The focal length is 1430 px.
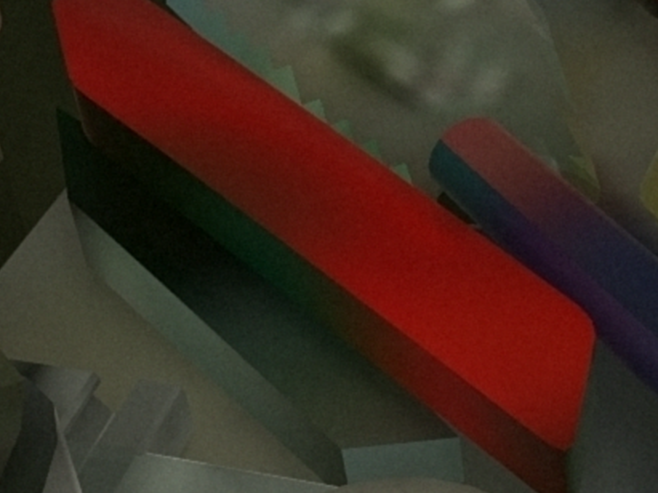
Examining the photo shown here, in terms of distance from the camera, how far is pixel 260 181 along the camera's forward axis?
0.235 m

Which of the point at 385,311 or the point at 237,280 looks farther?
the point at 237,280

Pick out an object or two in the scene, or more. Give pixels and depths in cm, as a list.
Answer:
- red stapler (175, 204): 24.7 cm

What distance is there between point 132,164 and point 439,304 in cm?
7.0

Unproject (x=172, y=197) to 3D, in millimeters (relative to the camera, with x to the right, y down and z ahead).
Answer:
(-27, -8, 247)

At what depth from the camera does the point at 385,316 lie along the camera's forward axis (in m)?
0.208

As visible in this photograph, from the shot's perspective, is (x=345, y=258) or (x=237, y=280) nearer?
(x=345, y=258)

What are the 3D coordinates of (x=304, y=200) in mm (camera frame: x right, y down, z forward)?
(-4, -7, 231)

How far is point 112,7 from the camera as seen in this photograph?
0.949ft

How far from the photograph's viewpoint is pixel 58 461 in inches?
6.87

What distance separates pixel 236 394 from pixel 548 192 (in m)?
0.061

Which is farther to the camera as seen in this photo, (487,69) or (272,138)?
(487,69)

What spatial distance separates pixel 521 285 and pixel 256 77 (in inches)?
3.04

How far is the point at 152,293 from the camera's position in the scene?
25.2 cm

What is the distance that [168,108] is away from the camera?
0.830ft

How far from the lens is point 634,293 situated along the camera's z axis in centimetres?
21.1

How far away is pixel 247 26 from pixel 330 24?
0.021 metres

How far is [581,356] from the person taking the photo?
0.205 m
